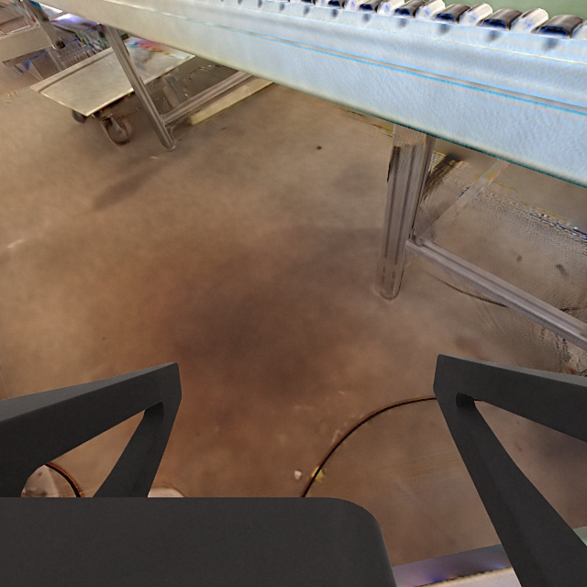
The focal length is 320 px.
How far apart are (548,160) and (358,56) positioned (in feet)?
0.850

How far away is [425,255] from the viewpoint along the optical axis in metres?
0.913

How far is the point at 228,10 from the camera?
1.724 feet

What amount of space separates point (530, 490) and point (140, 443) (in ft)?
0.335

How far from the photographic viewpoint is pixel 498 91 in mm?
312

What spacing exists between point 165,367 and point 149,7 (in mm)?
941

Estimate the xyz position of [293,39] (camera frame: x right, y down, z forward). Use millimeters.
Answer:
(1, -373, 465)

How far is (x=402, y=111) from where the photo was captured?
400 millimetres

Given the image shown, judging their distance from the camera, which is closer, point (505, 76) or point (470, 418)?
point (470, 418)

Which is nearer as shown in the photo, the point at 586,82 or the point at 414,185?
the point at 586,82

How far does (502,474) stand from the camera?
8.0 cm

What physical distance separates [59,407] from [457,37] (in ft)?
1.406

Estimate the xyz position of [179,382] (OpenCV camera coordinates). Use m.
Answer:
(-0.039, 0.031, 0.109)

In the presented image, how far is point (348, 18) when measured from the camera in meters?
0.384

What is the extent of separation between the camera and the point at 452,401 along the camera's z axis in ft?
0.321

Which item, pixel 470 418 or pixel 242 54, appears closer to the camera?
pixel 470 418

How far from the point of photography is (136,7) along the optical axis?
731mm
